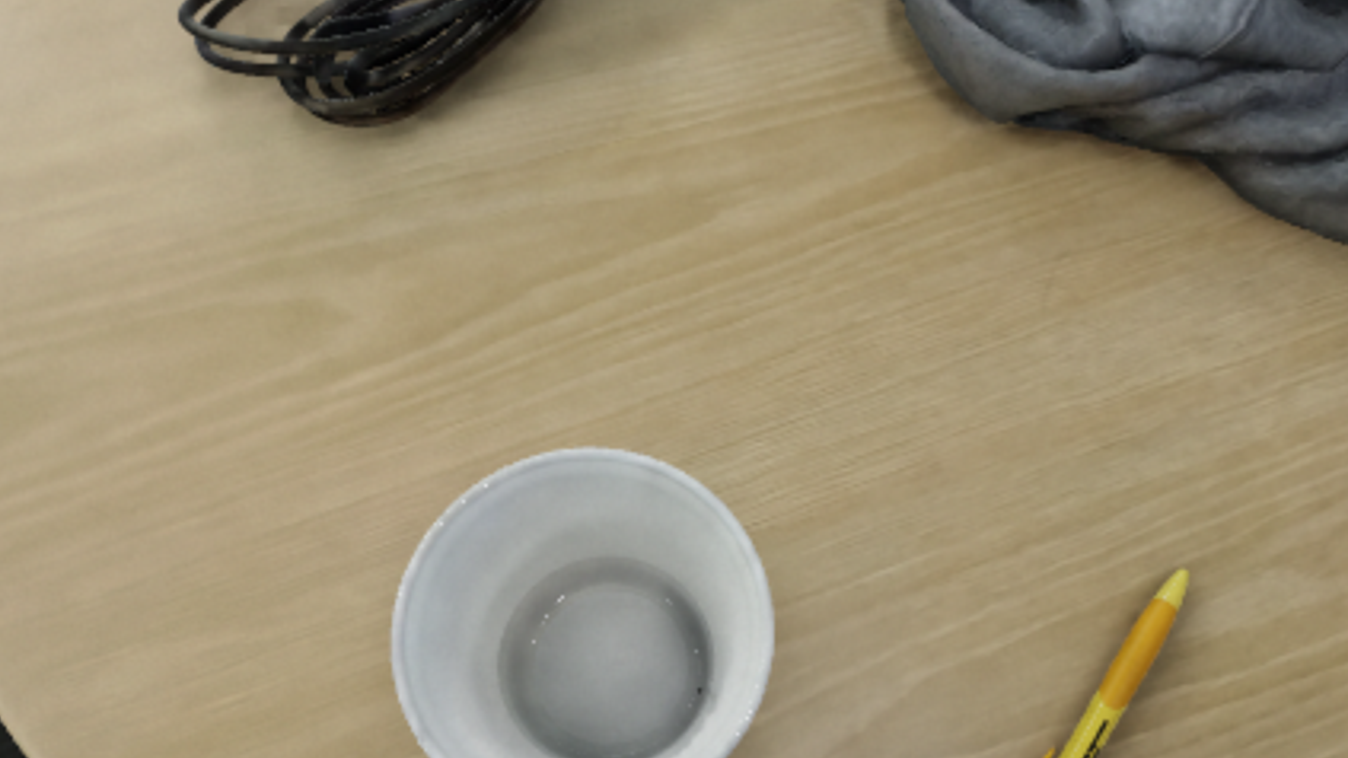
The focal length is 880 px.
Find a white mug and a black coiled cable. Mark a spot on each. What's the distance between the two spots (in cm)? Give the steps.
White mug: at (565, 622), depth ≈ 30.0 cm
Black coiled cable: at (387, 36), depth ≈ 33.4 cm
Gap in the image plane ≈ 23.1 cm
Depth gap = 33.4 − 30.0 = 3.4 cm
Distance = √(gap in the image plane² + depth gap²) = √(23.1² + 3.4²) = 23.3 cm
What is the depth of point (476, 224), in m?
0.356
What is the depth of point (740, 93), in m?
0.385
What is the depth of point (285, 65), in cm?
35.4
